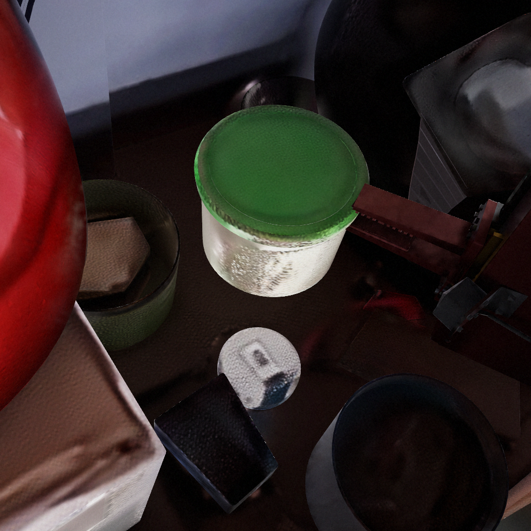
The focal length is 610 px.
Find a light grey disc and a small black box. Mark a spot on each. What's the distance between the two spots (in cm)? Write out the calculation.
Light grey disc: pixel (261, 379), depth: about 45.9 cm
Small black box: pixel (216, 414), depth: about 42.4 cm
Gap across the image: about 3.6 cm
Depth gap = 45.9 - 42.4 = 3.5 cm
Distance = sqrt(gap across the image^2 + depth gap^2) = sqrt(3.6^2 + 3.5^2) = 5.0 cm
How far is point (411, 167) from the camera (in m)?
0.447
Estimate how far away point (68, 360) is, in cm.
28.8
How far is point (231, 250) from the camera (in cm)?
41.9
